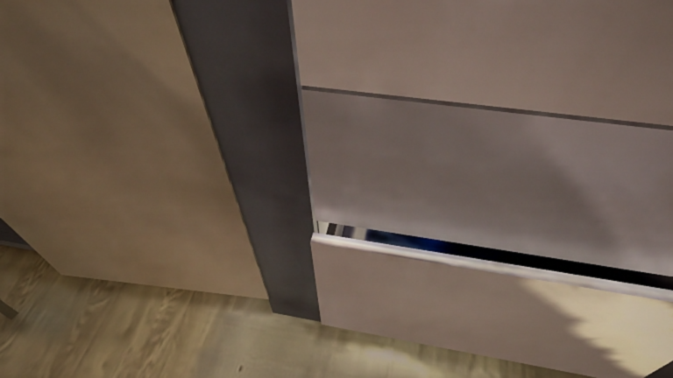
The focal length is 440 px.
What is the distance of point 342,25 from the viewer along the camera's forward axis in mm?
362

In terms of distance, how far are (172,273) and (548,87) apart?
683mm

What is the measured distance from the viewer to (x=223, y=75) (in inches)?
16.92

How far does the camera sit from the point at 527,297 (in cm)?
57.1

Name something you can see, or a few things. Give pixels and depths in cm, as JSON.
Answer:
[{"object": "drawer", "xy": [351, 287], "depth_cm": 65.2}]

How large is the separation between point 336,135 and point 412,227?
17.4cm

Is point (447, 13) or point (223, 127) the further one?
point (223, 127)

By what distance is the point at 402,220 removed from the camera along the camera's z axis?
1.807ft

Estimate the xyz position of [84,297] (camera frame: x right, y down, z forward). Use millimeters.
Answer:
(-528, 227, 913)

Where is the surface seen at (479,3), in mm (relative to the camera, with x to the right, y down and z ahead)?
(107, -138, 325)

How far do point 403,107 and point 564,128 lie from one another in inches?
5.74

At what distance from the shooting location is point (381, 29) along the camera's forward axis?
1.171 feet

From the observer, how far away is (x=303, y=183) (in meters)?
0.535

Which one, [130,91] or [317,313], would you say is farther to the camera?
[317,313]

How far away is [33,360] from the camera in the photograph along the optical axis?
832mm

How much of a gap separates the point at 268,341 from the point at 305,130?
1.707ft

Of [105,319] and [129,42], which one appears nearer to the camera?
[129,42]

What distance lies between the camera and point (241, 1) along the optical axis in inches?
14.32
